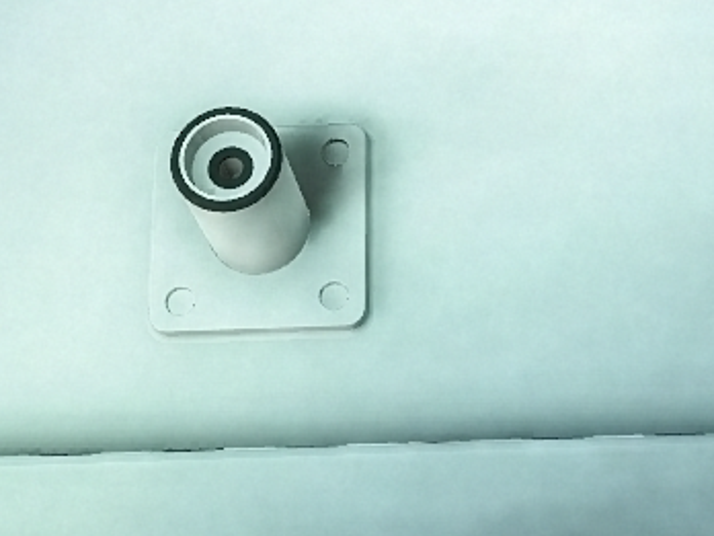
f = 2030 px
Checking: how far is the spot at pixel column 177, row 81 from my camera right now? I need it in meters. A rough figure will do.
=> Approximately 0.17 meters.
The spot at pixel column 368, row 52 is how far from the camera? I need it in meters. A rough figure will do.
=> Approximately 0.17 meters.
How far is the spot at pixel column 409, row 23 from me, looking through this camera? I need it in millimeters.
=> Estimated at 173 millimeters.
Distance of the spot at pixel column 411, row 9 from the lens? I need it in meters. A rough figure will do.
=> The spot at pixel column 411, row 9 sits about 0.17 meters away.
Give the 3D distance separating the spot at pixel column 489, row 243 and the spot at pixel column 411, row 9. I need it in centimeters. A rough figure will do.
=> Straight line: 2 centimeters.
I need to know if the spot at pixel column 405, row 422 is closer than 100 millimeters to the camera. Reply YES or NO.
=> NO.
